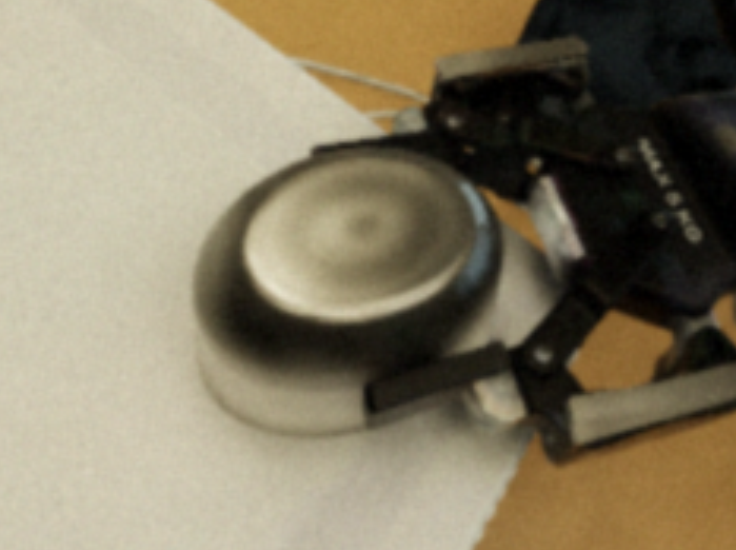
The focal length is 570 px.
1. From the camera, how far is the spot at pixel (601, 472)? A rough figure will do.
13 inches.
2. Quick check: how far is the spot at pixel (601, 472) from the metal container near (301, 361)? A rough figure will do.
11 inches.
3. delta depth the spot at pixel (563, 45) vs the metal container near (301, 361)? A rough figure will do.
2 inches.
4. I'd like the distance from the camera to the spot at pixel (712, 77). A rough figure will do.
14 inches.
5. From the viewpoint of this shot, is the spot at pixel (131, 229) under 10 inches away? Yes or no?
Yes.
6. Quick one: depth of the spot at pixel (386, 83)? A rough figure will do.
18 inches.
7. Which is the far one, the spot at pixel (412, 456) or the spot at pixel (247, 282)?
The spot at pixel (412, 456).
